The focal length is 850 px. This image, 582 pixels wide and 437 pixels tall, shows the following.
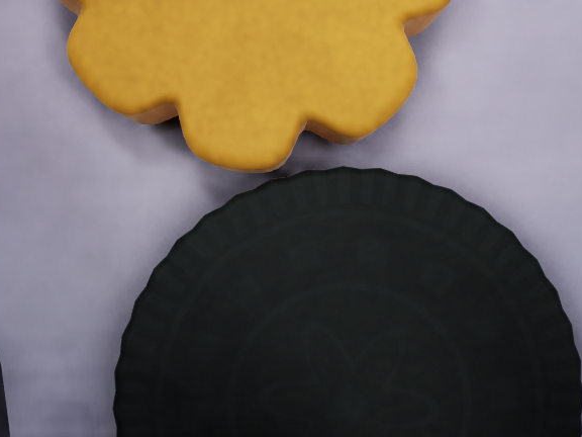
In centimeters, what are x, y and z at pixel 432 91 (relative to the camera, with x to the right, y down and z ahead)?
(1.6, -1.4, 9.4)

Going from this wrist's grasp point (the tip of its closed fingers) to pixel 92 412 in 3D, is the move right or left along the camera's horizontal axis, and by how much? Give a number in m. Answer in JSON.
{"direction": "left", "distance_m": 0.027}

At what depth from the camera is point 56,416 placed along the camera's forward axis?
0.095 meters

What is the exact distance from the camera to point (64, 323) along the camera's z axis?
94 millimetres

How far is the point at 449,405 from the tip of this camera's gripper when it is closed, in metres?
0.016

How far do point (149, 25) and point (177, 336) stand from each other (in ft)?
0.097

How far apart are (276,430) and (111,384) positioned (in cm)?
2.2

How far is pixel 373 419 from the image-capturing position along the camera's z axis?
3.25 inches

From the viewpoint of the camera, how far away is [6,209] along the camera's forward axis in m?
0.094

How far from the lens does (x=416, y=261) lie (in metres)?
0.082

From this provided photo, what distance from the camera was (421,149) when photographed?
3.71 inches

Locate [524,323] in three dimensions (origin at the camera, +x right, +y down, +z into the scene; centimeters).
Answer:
(2.3, 1.0, 8.2)

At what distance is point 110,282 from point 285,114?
2.9cm

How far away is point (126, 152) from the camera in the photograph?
3.69 inches

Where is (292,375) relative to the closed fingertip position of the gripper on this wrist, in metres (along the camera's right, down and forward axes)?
(-0.005, 0.000, 0.012)

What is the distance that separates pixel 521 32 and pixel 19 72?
0.056 meters

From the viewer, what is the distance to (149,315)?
8.2 centimetres

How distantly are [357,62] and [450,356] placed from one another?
30mm

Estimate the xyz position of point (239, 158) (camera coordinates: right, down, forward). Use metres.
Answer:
(-0.005, -0.006, 0.080)

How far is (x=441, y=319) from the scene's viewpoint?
82 millimetres

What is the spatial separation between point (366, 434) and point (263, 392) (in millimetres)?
11
